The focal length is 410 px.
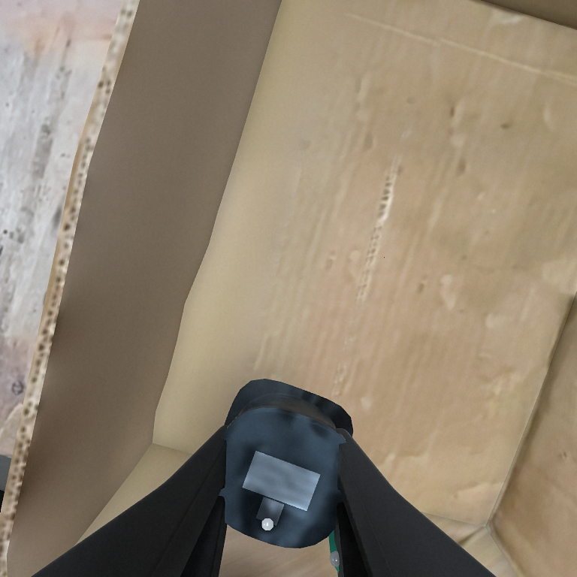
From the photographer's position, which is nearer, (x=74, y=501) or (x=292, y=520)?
(x=292, y=520)

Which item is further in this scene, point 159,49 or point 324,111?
point 324,111

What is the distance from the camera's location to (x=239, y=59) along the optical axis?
0.25 m

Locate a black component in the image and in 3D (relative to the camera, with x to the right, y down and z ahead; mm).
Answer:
[300, 478], at (3, 45, 97)

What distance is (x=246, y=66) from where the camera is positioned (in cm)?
26.0

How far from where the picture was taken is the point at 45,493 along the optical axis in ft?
0.58

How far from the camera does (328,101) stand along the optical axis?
292 mm

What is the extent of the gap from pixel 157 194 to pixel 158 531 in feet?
0.57

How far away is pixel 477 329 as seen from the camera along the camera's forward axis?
0.997ft

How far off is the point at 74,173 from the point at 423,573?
0.16 meters

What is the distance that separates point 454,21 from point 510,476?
335mm

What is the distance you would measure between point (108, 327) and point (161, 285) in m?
0.06

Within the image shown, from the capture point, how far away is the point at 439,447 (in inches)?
12.21

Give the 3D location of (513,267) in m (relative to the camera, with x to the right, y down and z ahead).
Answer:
(0.166, -0.016, 0.301)

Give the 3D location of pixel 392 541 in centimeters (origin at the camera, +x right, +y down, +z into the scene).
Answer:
(1.5, 3.7, 6.0)

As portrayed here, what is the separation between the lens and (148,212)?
0.660 feet

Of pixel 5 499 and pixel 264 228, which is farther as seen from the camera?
pixel 264 228

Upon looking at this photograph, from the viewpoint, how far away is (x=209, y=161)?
0.25 meters
